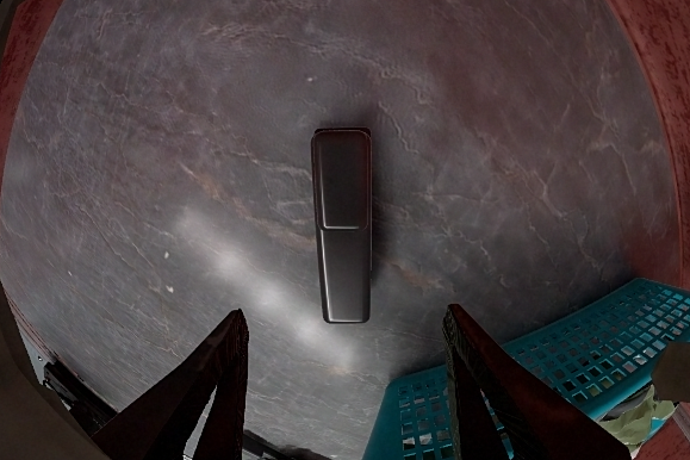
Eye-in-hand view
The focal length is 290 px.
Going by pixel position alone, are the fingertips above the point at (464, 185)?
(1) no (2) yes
1
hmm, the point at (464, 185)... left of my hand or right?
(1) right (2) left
1
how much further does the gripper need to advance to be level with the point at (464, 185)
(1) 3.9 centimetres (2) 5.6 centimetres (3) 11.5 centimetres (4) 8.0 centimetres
4
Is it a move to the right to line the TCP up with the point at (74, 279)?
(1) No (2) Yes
1
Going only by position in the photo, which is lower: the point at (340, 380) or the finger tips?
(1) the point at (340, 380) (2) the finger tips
1
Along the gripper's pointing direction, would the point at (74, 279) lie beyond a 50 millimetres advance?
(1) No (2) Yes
2
